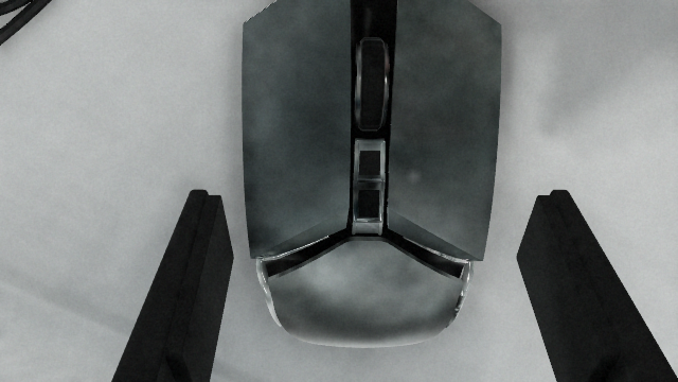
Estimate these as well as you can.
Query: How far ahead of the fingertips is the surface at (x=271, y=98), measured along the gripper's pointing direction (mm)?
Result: 17 mm.
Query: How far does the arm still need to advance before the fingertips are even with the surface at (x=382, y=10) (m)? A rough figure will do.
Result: 0.03 m.
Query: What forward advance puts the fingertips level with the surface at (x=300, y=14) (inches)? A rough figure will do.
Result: 1 in.
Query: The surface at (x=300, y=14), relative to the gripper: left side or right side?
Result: Left.
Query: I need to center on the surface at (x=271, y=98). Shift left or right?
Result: Left.
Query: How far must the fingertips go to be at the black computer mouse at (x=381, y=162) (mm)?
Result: 16 mm.
